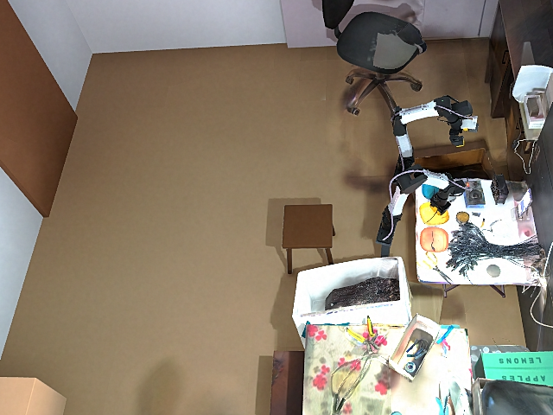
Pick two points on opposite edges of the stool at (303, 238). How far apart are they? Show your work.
Real span ~ 28.0 cm
Opposite edges: (282, 239), (332, 238)
Apparent span = sqrt((332 - 282)**2 + (239 - 238)**2) = 50 px
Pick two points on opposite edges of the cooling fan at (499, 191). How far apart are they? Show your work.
Real span ~ 16.0 cm
Opposite edges: (495, 174), (503, 203)
Apparent span = sqrt((503 - 495)**2 + (203 - 174)**2) = 30 px
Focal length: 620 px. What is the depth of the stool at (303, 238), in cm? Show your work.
Depth = focal length * real span / apparent span = 620 * 28.0 / 50 = 347.2 cm
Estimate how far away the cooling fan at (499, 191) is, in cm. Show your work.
Depth = focal length * real span / apparent span = 620 * 16.0 / 30 = 330.7 cm
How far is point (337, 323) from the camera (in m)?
3.08
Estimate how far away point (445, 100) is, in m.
2.91
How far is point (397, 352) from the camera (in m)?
2.83
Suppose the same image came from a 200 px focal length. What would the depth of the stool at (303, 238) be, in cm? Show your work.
Depth = focal length * real span / apparent span = 200 * 28.0 / 50 = 112.0 cm
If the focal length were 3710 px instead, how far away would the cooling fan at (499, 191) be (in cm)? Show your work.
Depth = focal length * real span / apparent span = 3710 * 16.0 / 30 = 1978.7 cm
